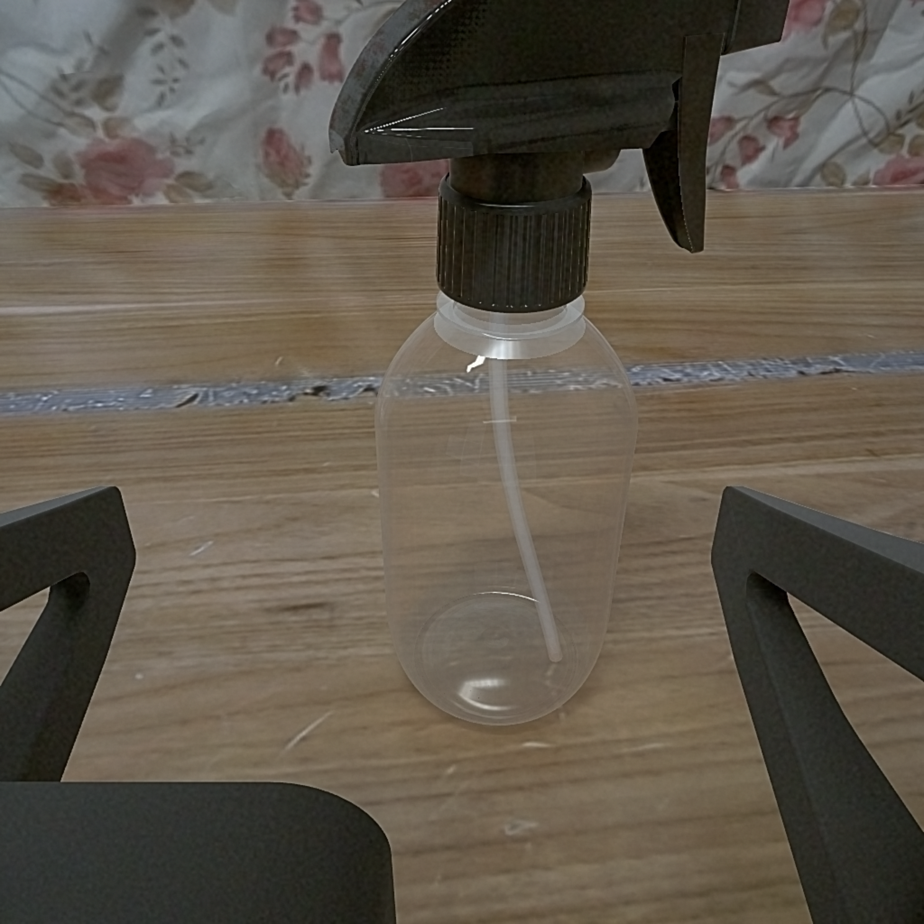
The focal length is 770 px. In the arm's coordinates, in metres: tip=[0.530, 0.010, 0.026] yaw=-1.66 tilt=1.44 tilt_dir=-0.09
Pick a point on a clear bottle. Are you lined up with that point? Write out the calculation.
Clear bottle: pixel (543, 472)
Spot straight below the gripper: (435, 862)
Error right in the image: about 0.023 m
Error up in the image: about 0.034 m
Image right, in the arm's axes = (cos(yaw), sin(yaw)) = (cos(-1.66), sin(-1.66)) = (-0.089, -0.996)
Image up, in the arm's axes = (-sin(yaw), cos(yaw)) = (0.996, -0.089)
Move = error right * image right + error up * image up = 0.023 * (-0.089, -0.996) + 0.034 * (0.996, -0.089) = (0.032, -0.026) m
Target = tip + move = (0.530, 0.010) + (0.032, -0.026) = (0.562, -0.016) m
Length of the move = sqrt(0.032^2 + (-0.026)^2) = 0.041 m
Lined up (within 0.02 m)? 0.041 >= 0.02, so no
